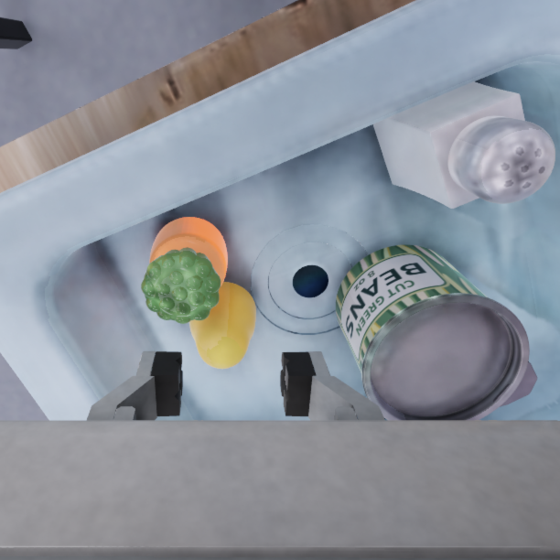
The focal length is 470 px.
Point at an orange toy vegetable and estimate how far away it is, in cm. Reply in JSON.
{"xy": [188, 252], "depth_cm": 18.7}
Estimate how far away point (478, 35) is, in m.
0.143
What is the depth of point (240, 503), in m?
0.105
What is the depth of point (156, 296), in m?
0.190
